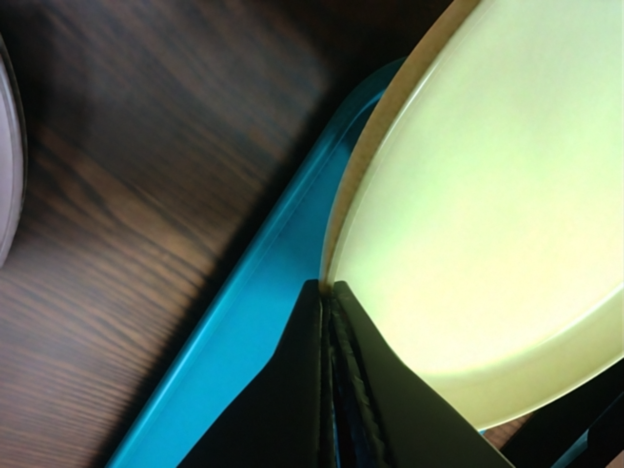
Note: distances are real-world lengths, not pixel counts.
Going straight from point (411, 13) to point (455, 254) covers 0.101 m.
The range from the camera to point (135, 114) is 0.138 m.
Measured from the camera, point (455, 254) is 0.126 m away.
Point (227, 347) and point (536, 462) sit about 0.394 m from each other.
Point (411, 13) appears at a camera distance of 0.161 m.
The depth of point (227, 347) is 0.203 m.
The distance from point (56, 192) to point (135, 114) is 0.039 m.
